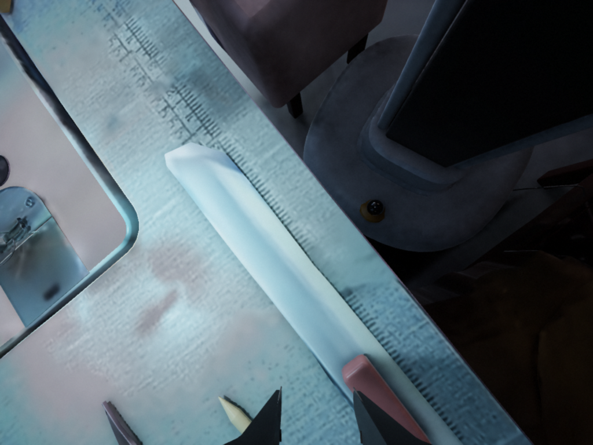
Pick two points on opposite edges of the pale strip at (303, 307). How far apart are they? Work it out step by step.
True span ≈ 3.3 cm
Edges: (287, 320), (331, 285)
Span in the image = √((331 - 287)² + (320 - 285)²) = 56 px
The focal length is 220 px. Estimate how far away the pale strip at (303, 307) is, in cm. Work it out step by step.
Distance from the camera = focal length · true span / span in the image = 220 · 3.3 / 56 = 13.0 cm
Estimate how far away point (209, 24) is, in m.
0.65
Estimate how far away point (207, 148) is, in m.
0.14
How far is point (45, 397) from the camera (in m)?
0.15
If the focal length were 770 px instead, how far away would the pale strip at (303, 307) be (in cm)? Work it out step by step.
Distance from the camera = focal length · true span / span in the image = 770 · 3.3 / 56 = 45.4 cm
